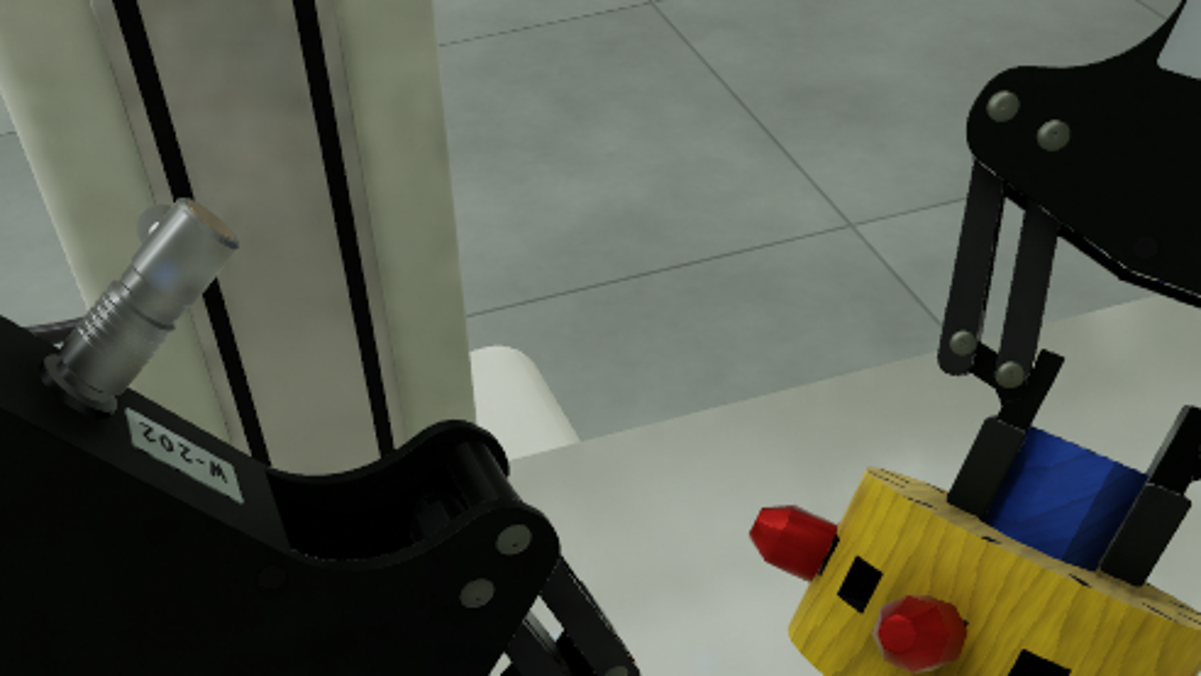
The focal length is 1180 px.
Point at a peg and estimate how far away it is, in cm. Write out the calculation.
Location: (792, 545)
Opposite edges: (754, 519), (829, 557)
Apparent span = √((829 − 754)² + (557 − 519)²) = 84 px
True span ≈ 1.6 cm
Distance = focal length × true span / apparent span = 1180 × 1.6 / 84 = 22.5 cm
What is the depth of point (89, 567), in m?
0.148
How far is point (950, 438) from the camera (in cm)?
42.4
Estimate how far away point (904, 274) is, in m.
1.661
